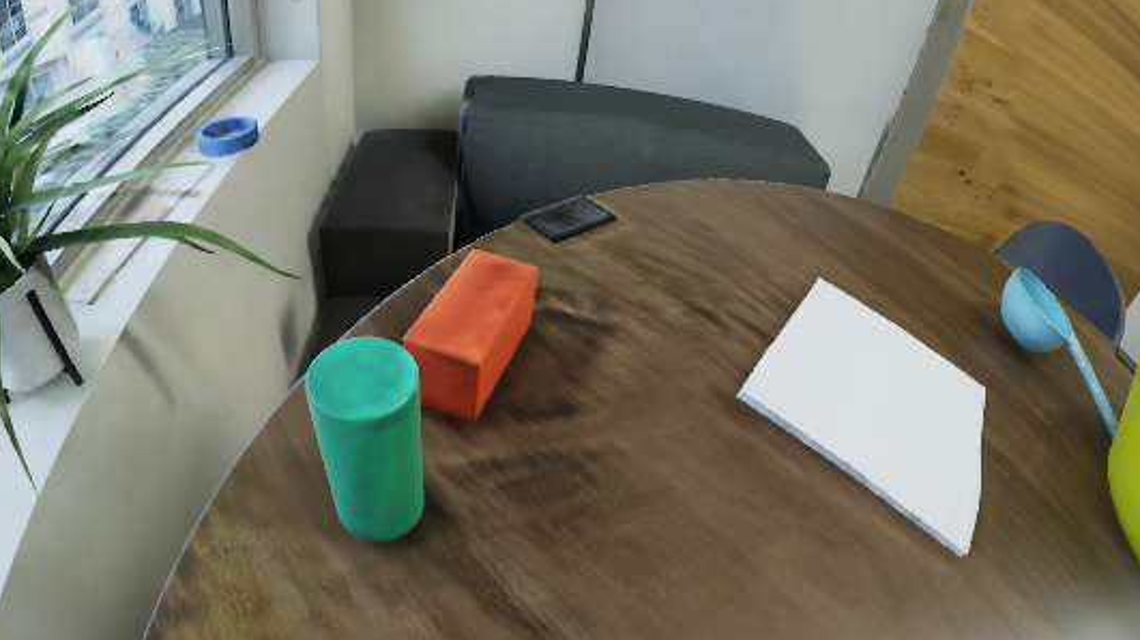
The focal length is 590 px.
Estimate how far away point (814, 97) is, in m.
1.31
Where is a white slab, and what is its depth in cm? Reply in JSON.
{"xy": [887, 402], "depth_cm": 23.2}
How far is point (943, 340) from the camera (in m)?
0.28
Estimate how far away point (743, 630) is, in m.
0.17
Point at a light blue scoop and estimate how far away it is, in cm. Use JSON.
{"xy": [1022, 293], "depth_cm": 26.5}
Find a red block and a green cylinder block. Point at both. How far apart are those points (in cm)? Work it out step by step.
Red block: pixel (490, 325), depth ≈ 20.2 cm
Green cylinder block: pixel (342, 383), depth ≈ 14.0 cm
Offset in the image plane ≈ 4.2 cm
Depth offset = 20.2 - 14.0 = 6.2 cm
Total distance = √(offset in the image plane² + depth offset²) = √(4.2² + 6.2²) = 7.5 cm
